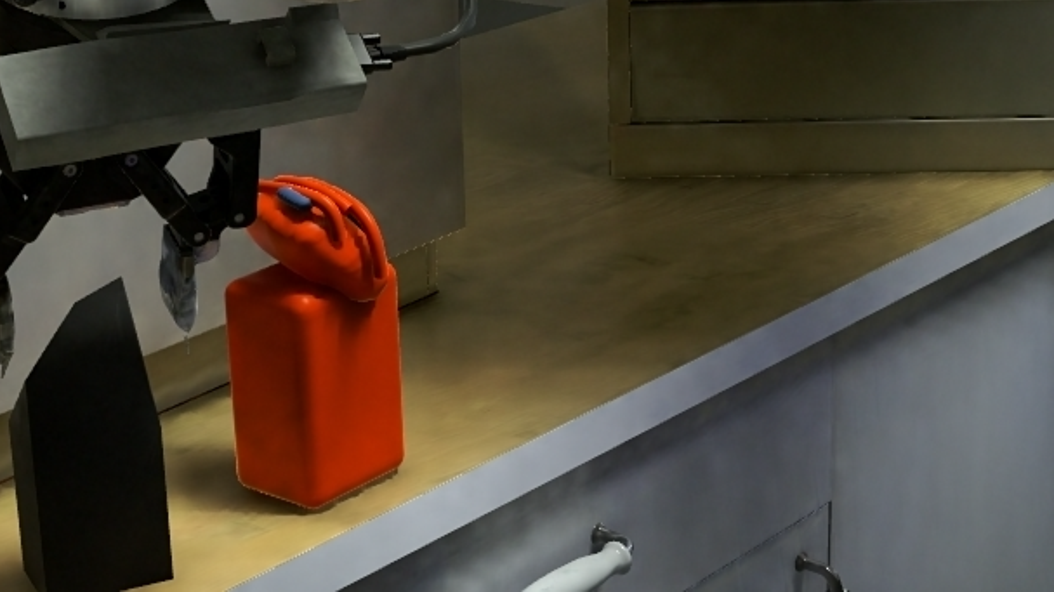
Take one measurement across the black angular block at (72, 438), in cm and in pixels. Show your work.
Real size ≈ 6.9 cm
Edges: (10, 445), (161, 429)
Apparent size = √((161 − 10)² + (445 − 429)²) = 152 px
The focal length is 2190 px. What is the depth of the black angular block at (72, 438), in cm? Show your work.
Distance = focal length × real size ÷ apparent size = 2190 × 6.9 ÷ 152 = 99.4 cm
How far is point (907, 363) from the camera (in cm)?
144.1
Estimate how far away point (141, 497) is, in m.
0.968
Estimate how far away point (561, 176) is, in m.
1.570
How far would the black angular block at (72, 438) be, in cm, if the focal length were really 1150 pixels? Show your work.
Distance = focal length × real size ÷ apparent size = 1150 × 6.9 ÷ 152 = 52.2 cm
